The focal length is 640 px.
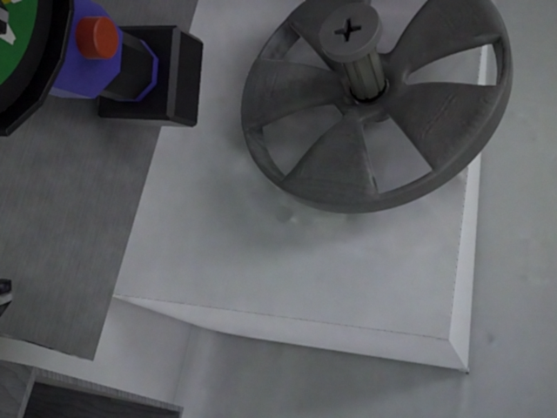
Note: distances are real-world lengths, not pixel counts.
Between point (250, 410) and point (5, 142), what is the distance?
2.458 feet

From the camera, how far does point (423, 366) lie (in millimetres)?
1003

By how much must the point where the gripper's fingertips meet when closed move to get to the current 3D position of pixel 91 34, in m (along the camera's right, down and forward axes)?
(-0.027, -0.085, 0.197)

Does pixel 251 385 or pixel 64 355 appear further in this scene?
pixel 251 385

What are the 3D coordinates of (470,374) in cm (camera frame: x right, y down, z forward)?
(29.2, 25.1, 98.0)

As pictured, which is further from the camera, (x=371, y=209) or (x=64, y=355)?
(x=64, y=355)

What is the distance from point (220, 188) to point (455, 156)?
0.968ft

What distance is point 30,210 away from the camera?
433mm

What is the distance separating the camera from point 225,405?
1051 mm

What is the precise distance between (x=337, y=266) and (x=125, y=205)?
25.4 centimetres

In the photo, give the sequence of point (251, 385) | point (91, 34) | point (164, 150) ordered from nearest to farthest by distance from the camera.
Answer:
1. point (91, 34)
2. point (164, 150)
3. point (251, 385)

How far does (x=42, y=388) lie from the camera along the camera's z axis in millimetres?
534

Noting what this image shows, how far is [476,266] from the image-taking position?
103.8 cm

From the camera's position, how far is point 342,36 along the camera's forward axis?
2.006 feet

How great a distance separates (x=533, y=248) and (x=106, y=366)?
2.203 ft

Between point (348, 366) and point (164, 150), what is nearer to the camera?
point (164, 150)

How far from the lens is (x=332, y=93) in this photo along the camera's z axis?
70.6cm

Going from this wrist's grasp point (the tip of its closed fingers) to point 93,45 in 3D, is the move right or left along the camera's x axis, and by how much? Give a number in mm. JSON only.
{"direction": "left", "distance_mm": 27}

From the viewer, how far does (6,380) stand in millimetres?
332

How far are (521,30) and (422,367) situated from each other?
63.9cm

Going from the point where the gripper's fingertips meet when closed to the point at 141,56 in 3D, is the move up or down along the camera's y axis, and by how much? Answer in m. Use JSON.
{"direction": "up", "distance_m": 0.093}

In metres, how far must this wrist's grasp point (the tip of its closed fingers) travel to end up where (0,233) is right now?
0.26

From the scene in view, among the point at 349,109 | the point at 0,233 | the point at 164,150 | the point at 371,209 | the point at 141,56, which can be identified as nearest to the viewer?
the point at 0,233

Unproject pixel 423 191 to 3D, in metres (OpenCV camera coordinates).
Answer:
(0.139, -0.017, 0.615)

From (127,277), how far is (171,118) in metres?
0.35

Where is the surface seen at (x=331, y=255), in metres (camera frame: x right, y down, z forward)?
(0.057, 0.051, 0.701)

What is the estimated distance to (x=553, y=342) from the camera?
0.96 metres
